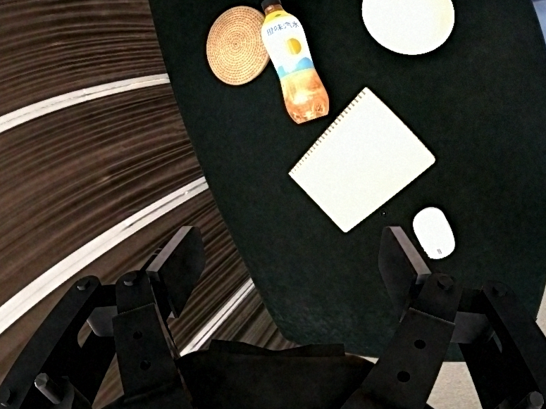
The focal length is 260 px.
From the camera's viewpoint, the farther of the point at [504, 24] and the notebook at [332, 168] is the notebook at [332, 168].
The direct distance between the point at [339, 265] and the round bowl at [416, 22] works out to 47.4 centimeters.
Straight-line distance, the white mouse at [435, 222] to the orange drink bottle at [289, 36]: 35.8 centimeters.
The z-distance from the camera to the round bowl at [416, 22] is 26.2 centimeters.
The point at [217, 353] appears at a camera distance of 5.1 centimeters.
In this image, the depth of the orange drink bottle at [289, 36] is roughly 32.4 centimeters.
